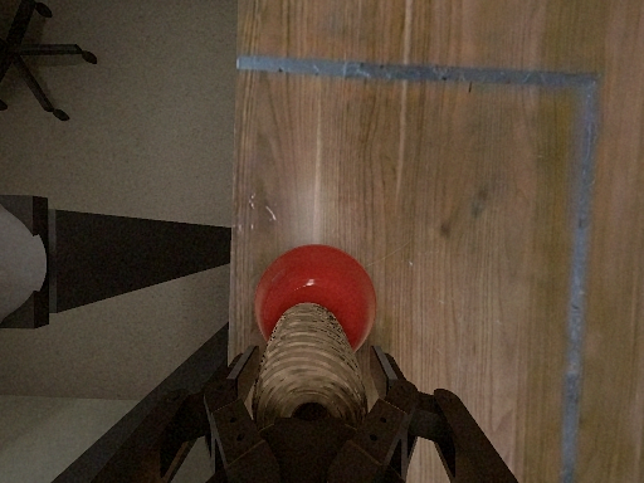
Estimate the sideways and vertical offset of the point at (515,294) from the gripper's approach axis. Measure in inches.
Right: 10.4 inches, up: 0.6 inches.
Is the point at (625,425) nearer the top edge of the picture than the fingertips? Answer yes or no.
No.
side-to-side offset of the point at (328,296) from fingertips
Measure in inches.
Right: 0.5 inches.
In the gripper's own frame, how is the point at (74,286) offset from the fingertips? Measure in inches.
Left: 13.9 inches, up: 0.8 inches, forward: 4.9 inches.
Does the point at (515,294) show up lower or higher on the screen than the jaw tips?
Higher.
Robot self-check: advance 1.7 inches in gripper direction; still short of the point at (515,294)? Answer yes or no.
Yes.
